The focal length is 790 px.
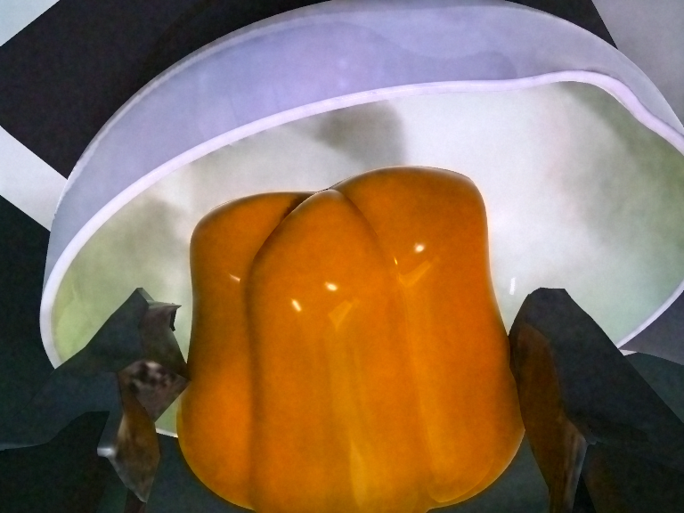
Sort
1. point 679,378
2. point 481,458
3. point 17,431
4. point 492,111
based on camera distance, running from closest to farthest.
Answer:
1. point 17,431
2. point 481,458
3. point 492,111
4. point 679,378

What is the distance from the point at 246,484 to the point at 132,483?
2.1cm

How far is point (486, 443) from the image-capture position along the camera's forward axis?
0.367 ft

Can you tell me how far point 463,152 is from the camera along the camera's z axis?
5.92 inches

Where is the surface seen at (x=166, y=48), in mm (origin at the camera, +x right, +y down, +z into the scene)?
(-33, -39, 149)

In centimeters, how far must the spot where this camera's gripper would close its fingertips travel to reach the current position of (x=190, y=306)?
6.6

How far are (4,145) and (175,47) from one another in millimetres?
51

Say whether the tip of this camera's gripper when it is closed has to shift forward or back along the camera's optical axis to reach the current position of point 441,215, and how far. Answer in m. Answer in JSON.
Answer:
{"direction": "back", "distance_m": 0.026}

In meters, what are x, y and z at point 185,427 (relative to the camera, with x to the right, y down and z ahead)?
(-0.023, 0.025, 0.117)

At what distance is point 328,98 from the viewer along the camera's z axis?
0.299 ft

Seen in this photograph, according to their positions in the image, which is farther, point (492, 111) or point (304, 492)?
point (492, 111)

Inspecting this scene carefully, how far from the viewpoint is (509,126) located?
0.15 meters

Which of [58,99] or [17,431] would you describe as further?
[58,99]

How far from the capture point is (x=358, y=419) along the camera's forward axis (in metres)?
0.10

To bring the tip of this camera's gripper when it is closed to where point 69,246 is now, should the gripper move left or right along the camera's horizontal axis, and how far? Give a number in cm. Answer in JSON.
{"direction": "left", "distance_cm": 3.7}

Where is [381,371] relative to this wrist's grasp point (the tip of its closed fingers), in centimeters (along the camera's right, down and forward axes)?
(0.4, 0.8, -1.9)

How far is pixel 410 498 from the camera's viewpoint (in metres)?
0.11

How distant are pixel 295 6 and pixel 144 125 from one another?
49 mm

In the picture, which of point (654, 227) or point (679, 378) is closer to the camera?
point (654, 227)

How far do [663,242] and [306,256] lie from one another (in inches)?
3.45

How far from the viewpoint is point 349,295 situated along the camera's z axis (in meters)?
0.09

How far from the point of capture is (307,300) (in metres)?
0.09

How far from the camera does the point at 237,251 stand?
93 millimetres

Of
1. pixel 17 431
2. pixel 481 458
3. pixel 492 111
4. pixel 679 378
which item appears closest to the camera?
pixel 17 431

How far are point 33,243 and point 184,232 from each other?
0.12 meters

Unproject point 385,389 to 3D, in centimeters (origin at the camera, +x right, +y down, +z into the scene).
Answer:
(0.5, 1.7, 9.9)
